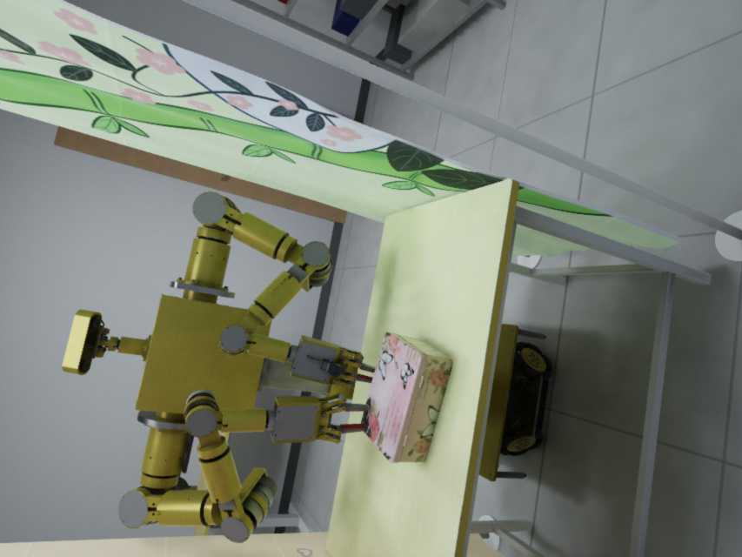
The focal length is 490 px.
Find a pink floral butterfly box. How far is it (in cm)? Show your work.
Position in the image: (404, 430)
Endpoints: (388, 460), (421, 340)
Span in pixels = √((421 - 388)² + (460 - 340)²) = 124 px
True span ≈ 26.9 cm
Depth = focal length · true span / span in pixels = 490 · 26.9 / 124 = 106.3 cm
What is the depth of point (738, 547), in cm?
115.7
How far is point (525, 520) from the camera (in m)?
1.72
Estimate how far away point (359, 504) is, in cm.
128.8
